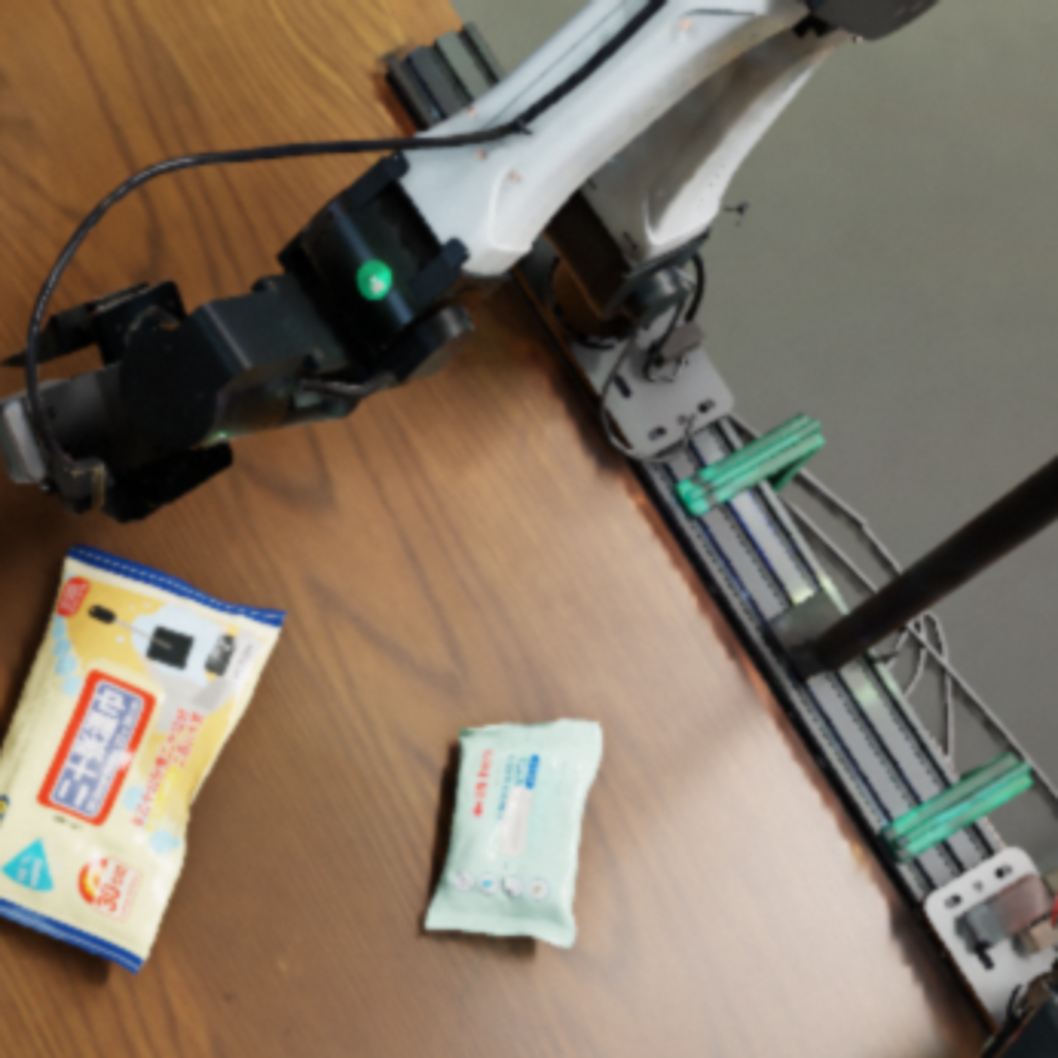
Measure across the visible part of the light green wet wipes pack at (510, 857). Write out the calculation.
True size ≈ 12.4 cm
Edge pixels: (499, 935), (530, 724)
Size in the image = √((530 - 499)² + (935 - 724)²) = 213 px
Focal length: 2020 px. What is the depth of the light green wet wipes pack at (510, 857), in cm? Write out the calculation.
Depth = focal length × true size / size in the image = 2020 × 12.4 / 213 = 117.6 cm
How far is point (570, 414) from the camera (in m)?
1.23
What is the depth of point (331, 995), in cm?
115.1
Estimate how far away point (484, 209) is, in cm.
88.0
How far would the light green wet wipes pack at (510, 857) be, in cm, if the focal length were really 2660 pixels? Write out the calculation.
Depth = focal length × true size / size in the image = 2660 × 12.4 / 213 = 154.9 cm
